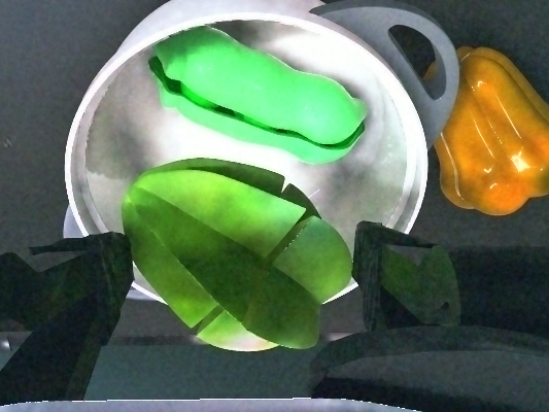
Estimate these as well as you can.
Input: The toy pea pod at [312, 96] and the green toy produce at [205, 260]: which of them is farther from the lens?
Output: the toy pea pod
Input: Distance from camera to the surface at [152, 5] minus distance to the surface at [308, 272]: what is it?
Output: 64 mm
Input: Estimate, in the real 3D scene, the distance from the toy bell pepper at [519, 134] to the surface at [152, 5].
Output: 137 mm
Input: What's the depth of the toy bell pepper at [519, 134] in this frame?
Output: 226 mm
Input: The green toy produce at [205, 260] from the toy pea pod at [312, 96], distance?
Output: 92 mm
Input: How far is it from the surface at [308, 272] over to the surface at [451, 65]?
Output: 82 mm
